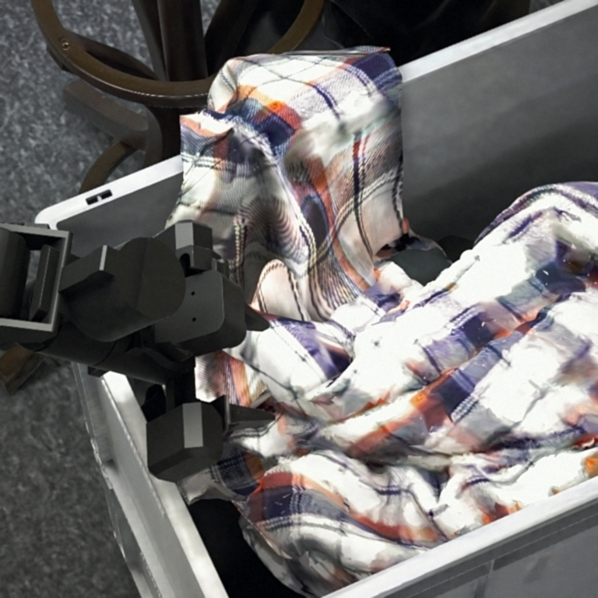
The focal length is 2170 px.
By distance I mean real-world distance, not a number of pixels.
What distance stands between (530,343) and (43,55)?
1049 millimetres

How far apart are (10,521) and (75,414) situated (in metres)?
0.141

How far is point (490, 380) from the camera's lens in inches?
68.55

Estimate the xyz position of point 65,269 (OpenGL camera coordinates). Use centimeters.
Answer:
(-15.6, 2.0, -145.3)

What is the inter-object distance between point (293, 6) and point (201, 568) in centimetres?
72.1

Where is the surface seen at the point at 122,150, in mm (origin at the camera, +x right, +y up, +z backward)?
(-201, 169, -2466)

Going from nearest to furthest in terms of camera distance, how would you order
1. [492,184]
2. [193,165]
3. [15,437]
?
[193,165] → [492,184] → [15,437]

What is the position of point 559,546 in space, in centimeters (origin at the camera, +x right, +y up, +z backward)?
(20.5, -19.5, -170.4)

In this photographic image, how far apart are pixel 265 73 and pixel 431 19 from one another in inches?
12.15

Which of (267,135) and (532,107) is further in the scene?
(532,107)

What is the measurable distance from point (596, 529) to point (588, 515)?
0.296 feet

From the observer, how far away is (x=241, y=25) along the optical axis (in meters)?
2.118

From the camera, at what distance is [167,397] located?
154.9 cm

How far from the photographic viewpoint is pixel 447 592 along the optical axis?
1677mm

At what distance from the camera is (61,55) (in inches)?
76.88

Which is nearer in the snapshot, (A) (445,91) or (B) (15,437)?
(A) (445,91)

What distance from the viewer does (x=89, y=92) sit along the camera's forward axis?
99.90 inches

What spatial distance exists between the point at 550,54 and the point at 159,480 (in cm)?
51.0

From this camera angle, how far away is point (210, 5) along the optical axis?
265.1 cm

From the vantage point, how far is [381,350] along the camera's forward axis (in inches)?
68.70

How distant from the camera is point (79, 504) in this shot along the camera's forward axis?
2367 millimetres

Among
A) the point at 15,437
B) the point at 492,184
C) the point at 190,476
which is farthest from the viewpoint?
the point at 15,437

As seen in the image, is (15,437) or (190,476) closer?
(190,476)
